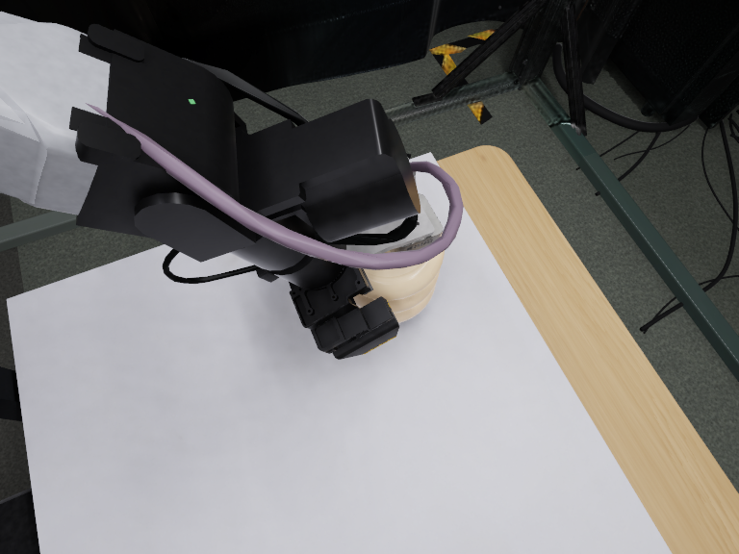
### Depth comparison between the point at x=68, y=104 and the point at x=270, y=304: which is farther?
The point at x=270, y=304

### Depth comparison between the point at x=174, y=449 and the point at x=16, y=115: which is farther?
The point at x=174, y=449

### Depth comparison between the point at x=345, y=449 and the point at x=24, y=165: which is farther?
The point at x=345, y=449

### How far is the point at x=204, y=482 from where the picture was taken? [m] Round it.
0.40 m

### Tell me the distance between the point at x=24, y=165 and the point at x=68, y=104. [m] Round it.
0.03 m

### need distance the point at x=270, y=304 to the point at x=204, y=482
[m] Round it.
0.18 m

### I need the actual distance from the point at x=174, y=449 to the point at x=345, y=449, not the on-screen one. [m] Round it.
0.16 m

